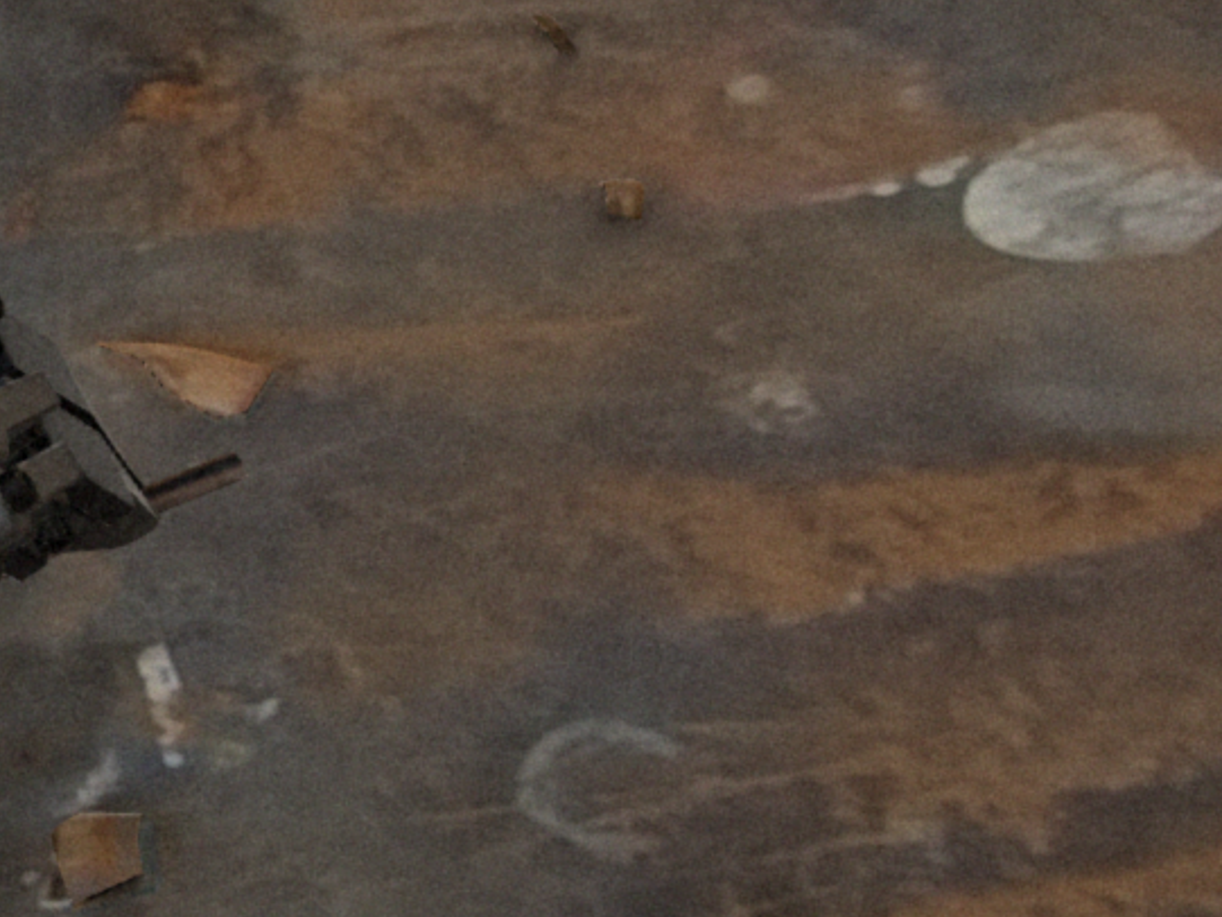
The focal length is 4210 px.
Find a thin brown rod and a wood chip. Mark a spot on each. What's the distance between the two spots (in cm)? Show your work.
Thin brown rod: at (211, 482), depth ~ 62.5 cm
Wood chip: at (91, 859), depth ~ 62.7 cm
Gap across the image ~ 5.9 cm
Depth gap = 62.7 - 62.5 = 0.2 cm
Total distance = sqrt(gap across the image**2 + depth gap**2) = sqrt(5.9**2 + 0.2**2) = 5.9 cm
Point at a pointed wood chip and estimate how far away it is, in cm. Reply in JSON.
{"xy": [222, 396], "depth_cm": 70.2}
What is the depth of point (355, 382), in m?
0.707
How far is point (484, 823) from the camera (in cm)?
63.7
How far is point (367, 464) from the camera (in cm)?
69.3
